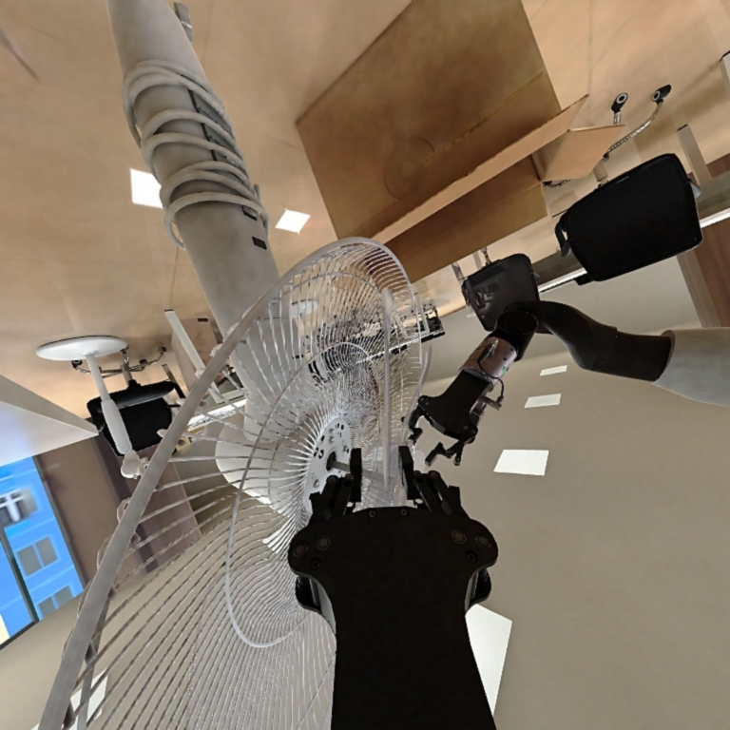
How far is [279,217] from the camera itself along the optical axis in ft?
3.733

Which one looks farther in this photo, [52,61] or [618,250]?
[618,250]

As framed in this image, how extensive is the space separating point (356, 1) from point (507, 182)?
22.84 inches

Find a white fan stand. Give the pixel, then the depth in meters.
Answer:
[180,144], 0.205 meters

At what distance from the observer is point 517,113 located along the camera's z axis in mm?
544

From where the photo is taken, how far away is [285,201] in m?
1.060

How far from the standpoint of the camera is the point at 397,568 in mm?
92

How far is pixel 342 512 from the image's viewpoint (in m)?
0.120

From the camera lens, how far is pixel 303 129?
2.468ft

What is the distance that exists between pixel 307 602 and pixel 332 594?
28 mm

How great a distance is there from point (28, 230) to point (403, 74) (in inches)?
50.80

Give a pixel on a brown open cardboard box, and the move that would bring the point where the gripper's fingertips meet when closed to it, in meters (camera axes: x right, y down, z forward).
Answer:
(475, 148), offset (0.269, -0.615, 0.418)

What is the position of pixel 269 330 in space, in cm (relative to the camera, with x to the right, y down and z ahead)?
(-9.2, -3.4, 22.4)

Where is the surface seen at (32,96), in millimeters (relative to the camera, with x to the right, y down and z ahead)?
(-742, -599, 517)

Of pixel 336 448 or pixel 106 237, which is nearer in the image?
pixel 336 448

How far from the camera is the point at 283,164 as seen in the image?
0.885 meters

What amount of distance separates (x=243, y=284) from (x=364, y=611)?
0.240 metres

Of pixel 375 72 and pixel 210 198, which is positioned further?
pixel 375 72

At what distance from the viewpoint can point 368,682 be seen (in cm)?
6.6
